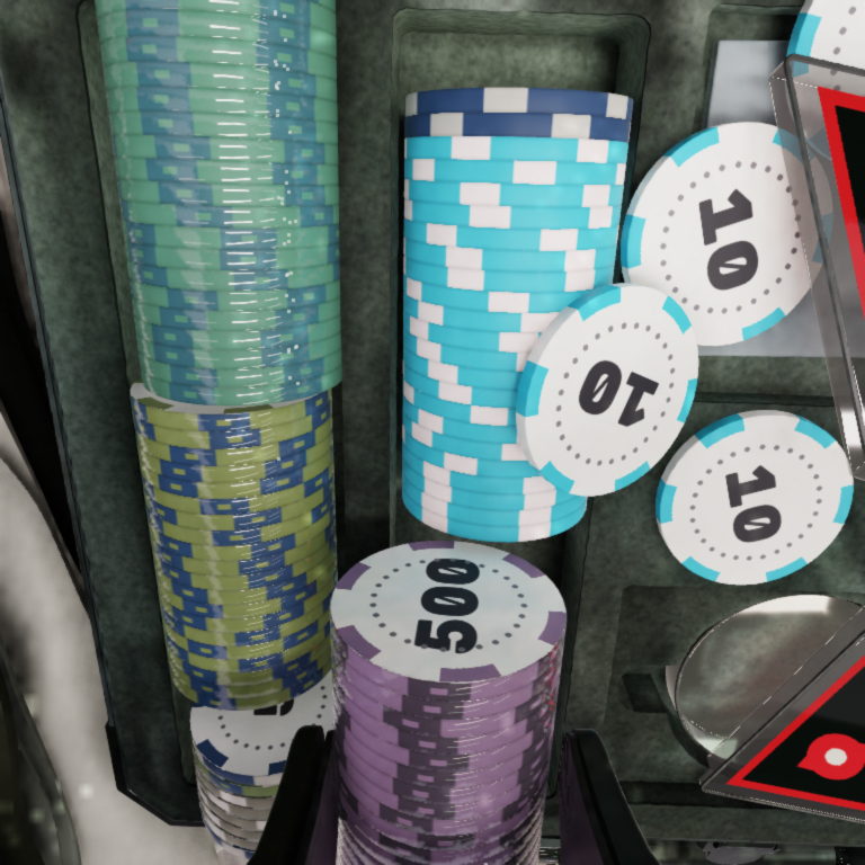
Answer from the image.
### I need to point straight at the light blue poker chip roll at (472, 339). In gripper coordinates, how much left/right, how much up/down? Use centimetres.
right by 0.5 centimetres, up by 8.2 centimetres

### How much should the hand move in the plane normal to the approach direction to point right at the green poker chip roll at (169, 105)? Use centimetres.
left by 4.1 centimetres, up by 11.8 centimetres

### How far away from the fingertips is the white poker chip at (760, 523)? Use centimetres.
roughly 8.3 centimetres

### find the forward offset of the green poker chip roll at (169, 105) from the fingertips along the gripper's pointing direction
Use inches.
roughly 0.4 inches

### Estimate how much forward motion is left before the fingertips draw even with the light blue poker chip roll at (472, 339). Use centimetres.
roughly 1.4 centimetres

